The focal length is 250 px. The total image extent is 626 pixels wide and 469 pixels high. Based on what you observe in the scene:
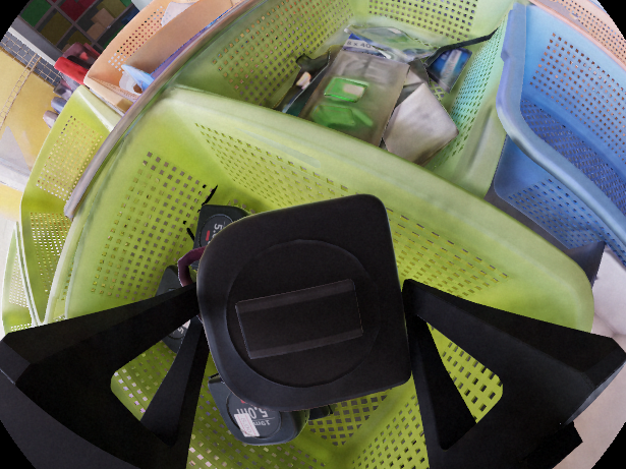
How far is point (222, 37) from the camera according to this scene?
7.68 inches

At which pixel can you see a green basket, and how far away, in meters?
(90, 114), 0.321 meters

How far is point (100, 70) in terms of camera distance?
0.973ft

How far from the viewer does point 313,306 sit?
68mm

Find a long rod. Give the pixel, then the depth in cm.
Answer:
[225,23], 16.6 cm

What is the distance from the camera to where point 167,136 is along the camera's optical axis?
202 mm

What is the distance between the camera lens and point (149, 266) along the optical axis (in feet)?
0.792

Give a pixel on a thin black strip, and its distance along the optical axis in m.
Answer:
[435,53], 0.248 m

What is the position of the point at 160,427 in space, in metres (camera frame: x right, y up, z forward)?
(-0.047, -0.060, 0.052)

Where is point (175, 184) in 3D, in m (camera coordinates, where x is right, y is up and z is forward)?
(-0.142, 0.051, 0.231)

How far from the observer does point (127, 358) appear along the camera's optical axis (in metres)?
0.040

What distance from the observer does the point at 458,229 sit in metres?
0.104

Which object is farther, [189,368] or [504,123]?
[504,123]

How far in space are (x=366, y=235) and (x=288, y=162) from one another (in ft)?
0.308

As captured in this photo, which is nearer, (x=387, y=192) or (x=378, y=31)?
(x=387, y=192)

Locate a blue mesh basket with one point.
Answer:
(522, 51)

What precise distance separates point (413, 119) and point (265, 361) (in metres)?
0.226

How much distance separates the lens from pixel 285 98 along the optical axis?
0.869 feet

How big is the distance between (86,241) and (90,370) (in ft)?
0.759

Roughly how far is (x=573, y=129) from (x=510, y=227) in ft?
1.097

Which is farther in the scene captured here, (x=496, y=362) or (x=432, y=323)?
(x=432, y=323)
